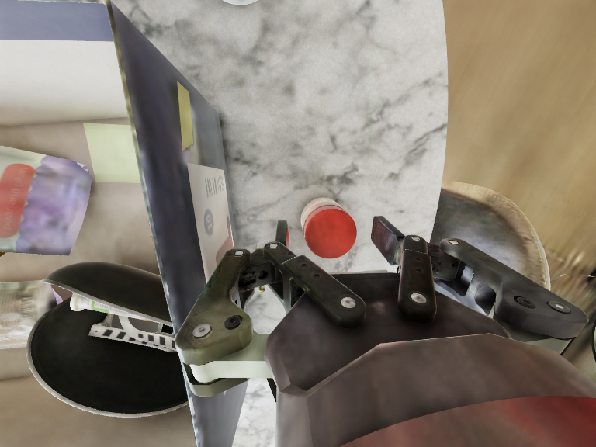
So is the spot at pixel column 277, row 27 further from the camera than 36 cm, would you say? No.
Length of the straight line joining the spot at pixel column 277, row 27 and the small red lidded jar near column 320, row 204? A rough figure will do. 16 cm.
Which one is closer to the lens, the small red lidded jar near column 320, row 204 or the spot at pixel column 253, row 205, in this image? The small red lidded jar near column 320, row 204.
